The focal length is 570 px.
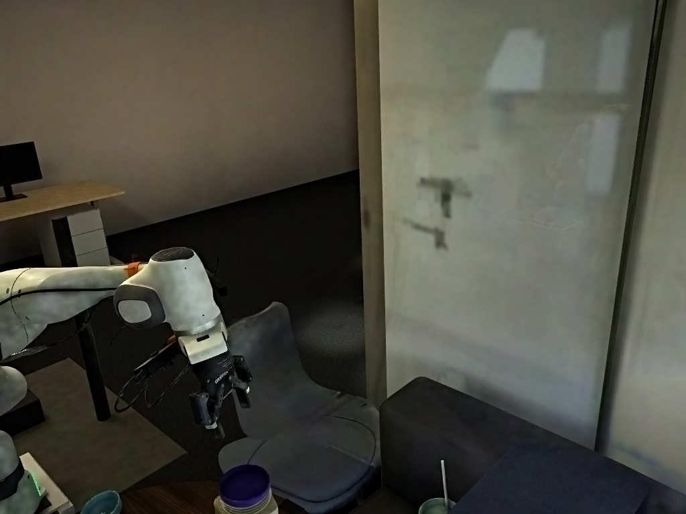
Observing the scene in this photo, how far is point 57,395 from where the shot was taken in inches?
81.85

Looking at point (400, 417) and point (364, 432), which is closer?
point (400, 417)

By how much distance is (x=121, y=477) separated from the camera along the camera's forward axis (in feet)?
5.493

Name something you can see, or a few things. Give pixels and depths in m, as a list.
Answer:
- purple lid [250, 480]: 1.080 m

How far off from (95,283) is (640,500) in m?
1.520

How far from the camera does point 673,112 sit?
151.0 cm

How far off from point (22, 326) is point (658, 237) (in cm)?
162.9

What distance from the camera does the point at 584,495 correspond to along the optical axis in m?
1.606

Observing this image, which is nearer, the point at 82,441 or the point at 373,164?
the point at 82,441

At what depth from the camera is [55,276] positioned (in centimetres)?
107.8

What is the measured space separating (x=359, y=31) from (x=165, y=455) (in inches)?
65.11

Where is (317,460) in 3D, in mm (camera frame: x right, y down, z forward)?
(-102, 808, 2271)

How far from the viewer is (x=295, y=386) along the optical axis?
265.7 cm

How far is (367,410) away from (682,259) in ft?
4.706

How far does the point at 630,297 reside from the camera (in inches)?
68.29

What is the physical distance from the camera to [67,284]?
1.084 metres

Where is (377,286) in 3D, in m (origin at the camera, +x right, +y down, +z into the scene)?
(0.153, 0.132, 2.539)

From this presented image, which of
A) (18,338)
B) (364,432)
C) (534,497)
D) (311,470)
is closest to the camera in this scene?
(18,338)
